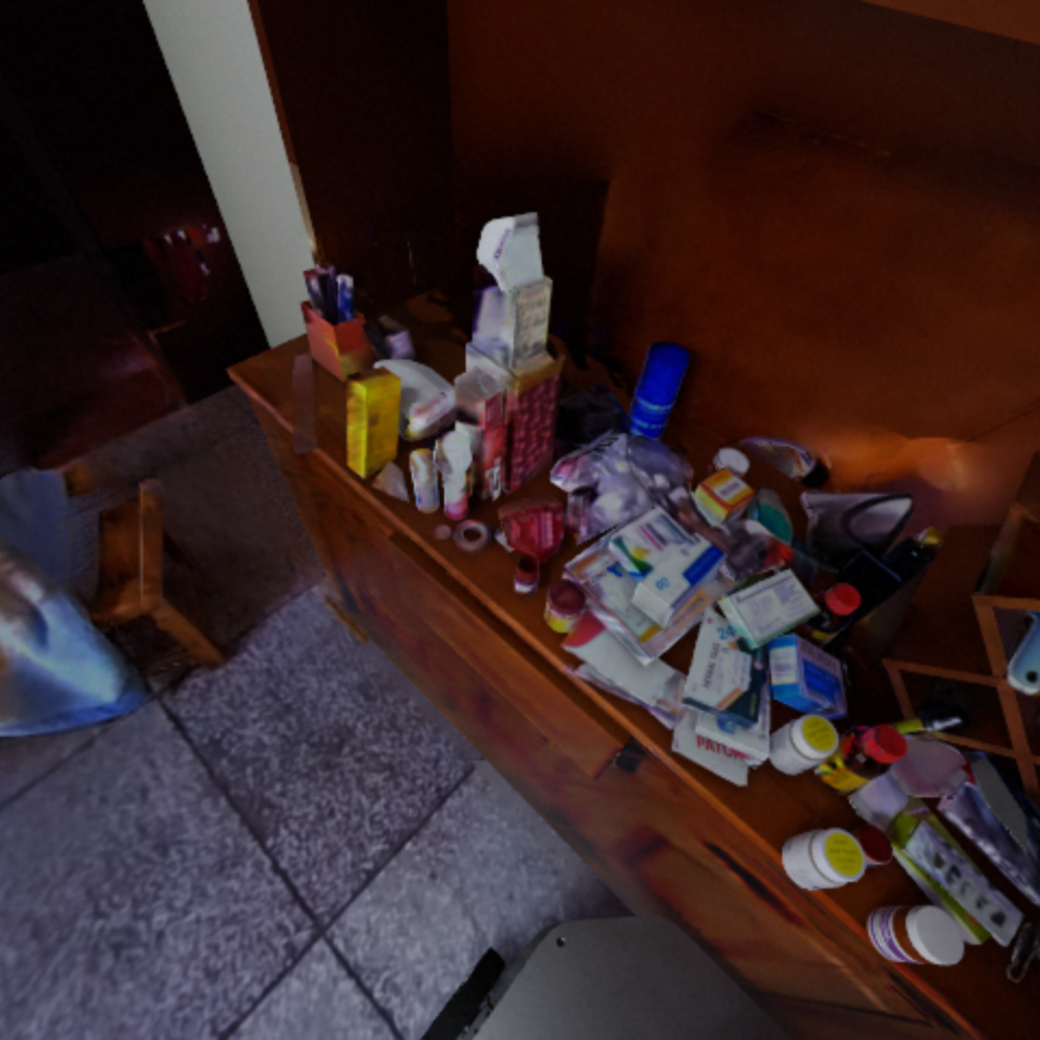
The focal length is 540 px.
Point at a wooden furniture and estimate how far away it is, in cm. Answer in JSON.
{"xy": [562, 696], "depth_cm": 60.8}
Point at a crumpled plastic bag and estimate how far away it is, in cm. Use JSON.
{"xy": [612, 497], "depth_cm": 64.0}
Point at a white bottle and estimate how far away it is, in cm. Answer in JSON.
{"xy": [802, 876], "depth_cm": 47.0}
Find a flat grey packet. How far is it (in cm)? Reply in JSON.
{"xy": [984, 776], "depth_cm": 52.9}
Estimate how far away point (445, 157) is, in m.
0.87
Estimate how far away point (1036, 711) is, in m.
0.51
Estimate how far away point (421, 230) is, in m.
0.92
